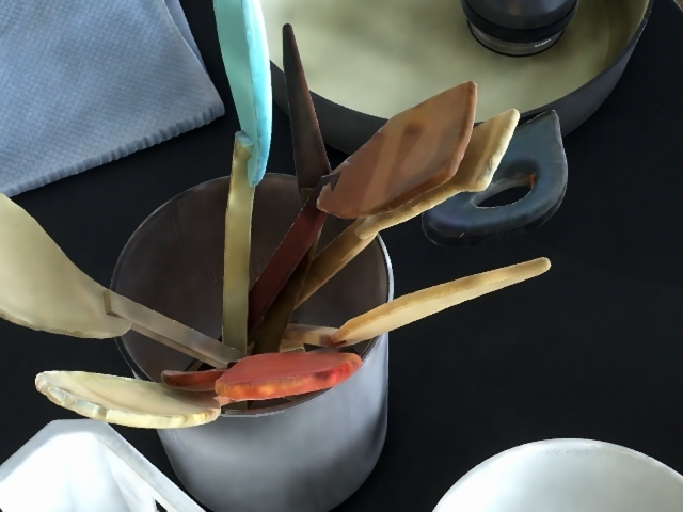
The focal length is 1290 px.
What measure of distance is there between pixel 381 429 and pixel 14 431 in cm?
21.3

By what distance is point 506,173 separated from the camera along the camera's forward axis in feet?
2.39

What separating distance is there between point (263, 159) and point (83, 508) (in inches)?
8.23

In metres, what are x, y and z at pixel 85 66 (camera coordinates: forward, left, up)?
(0.867, 0.172, 0.128)

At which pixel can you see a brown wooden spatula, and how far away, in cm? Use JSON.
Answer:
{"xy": [384, 174], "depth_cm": 55.5}

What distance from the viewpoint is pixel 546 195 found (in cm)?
71.8

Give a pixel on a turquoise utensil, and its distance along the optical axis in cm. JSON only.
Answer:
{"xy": [252, 52], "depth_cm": 55.4}

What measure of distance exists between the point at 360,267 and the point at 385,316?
0.14 m

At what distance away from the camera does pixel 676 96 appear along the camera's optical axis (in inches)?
33.36

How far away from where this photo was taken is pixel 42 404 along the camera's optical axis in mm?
745

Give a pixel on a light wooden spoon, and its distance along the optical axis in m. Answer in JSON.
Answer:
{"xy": [8, 250], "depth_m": 0.546}

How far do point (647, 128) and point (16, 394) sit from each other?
0.43 m

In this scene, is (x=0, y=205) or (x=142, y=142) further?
(x=142, y=142)

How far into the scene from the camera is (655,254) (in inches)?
30.90

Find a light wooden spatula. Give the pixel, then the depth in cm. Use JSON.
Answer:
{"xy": [342, 337], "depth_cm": 56.7}

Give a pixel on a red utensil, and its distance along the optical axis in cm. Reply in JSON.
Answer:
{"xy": [324, 366], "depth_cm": 51.5}

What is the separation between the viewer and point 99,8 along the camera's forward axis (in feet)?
2.94

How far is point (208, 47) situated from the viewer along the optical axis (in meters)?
0.88

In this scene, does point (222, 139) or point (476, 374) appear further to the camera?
point (222, 139)

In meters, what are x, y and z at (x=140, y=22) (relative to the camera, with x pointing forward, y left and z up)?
(0.886, 0.138, 0.160)

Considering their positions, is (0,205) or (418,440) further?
(418,440)

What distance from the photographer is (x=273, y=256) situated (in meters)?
0.63

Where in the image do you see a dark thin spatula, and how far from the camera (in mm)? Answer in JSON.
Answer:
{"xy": [310, 173], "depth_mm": 620}
